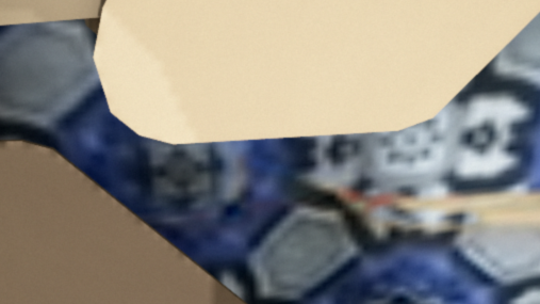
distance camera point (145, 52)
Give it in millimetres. 91 mm
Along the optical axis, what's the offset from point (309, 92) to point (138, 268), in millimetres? 35 mm
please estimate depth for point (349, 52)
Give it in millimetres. 91 mm
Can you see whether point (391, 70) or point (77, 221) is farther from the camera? point (77, 221)
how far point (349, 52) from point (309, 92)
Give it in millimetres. 7 mm
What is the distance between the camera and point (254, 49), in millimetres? 91 mm
